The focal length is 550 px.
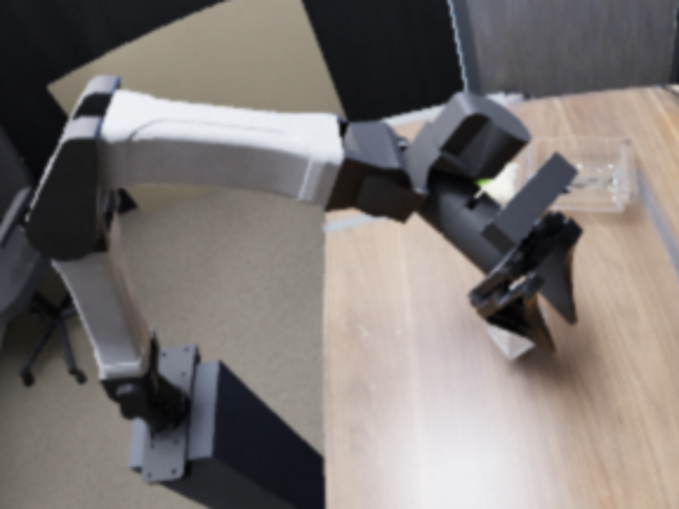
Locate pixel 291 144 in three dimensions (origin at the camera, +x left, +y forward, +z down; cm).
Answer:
(3.7, 40.8, -8.2)

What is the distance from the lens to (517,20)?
194.3 centimetres

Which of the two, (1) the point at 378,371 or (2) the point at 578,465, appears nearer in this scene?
(2) the point at 578,465

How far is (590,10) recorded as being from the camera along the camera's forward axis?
187.4cm

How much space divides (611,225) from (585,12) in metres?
1.63

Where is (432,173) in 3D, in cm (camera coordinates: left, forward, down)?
(-7.8, 46.5, -7.0)

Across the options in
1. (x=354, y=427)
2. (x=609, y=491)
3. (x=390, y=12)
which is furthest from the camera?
(x=390, y=12)

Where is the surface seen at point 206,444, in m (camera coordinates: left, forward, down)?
(0.175, 0.658, 0.233)

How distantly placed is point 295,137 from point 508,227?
0.555ft

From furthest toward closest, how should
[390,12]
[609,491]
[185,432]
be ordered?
[390,12]
[185,432]
[609,491]

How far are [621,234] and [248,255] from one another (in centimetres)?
166.7

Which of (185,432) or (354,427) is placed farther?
(185,432)

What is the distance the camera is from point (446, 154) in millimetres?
433

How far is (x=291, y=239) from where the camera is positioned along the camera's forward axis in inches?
84.05

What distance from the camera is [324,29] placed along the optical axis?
194.7 centimetres

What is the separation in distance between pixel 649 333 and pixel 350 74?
1768mm

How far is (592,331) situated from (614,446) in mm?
143

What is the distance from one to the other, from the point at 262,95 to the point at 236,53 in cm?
21.8

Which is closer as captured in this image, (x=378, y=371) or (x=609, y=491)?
(x=609, y=491)

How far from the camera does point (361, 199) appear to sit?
43.5cm

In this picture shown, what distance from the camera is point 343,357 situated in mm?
670

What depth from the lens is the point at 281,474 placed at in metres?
0.82

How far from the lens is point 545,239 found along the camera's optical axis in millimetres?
432
